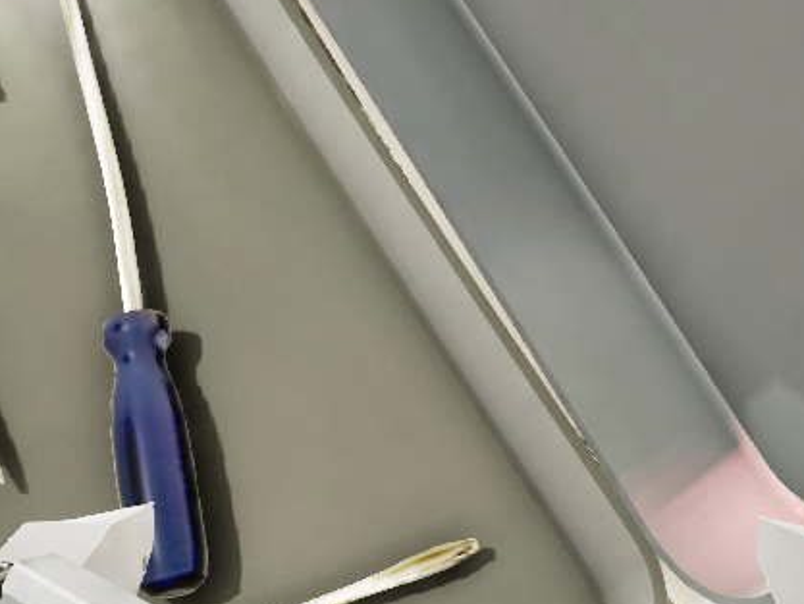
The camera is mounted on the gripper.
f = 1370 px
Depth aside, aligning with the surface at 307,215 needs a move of 4 cm to the left and 3 cm up.
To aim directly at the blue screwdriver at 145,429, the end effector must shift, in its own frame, down.
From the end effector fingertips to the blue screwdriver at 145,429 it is 15 cm.
